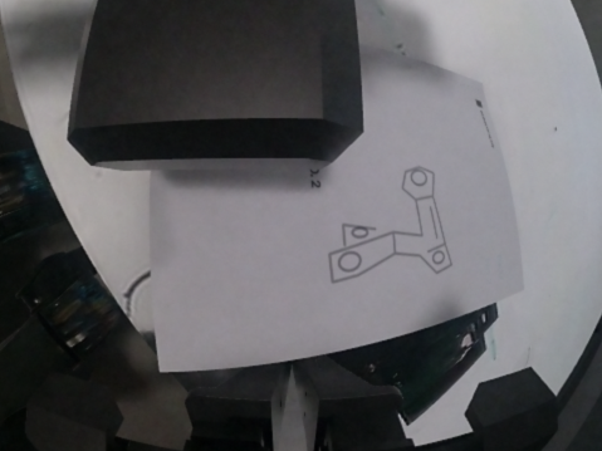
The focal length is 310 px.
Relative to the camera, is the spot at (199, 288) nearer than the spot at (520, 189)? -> Yes
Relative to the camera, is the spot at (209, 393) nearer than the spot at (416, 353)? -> Yes
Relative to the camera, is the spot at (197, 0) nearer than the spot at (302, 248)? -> Yes
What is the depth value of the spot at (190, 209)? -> 10.5 centimetres
